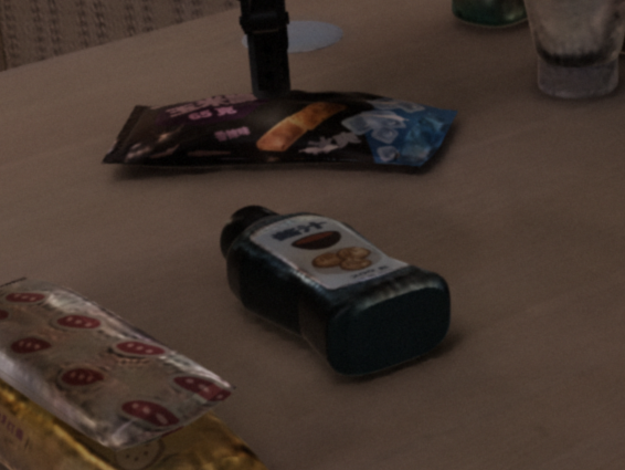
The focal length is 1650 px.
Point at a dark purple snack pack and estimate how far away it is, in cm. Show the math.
Location: (199, 131)
Edge pixels: (121, 130), (449, 126)
Apparent span = √((449 − 121)² + (130 − 126)²) = 328 px
Real span ≈ 20.3 cm
Depth = focal length × real span / apparent span = 1650 × 20.3 / 328 = 102.1 cm
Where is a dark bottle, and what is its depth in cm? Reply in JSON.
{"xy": [324, 274], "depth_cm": 75.9}
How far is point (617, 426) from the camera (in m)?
0.691
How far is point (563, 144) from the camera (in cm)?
98.6
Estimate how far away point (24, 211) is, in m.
0.965
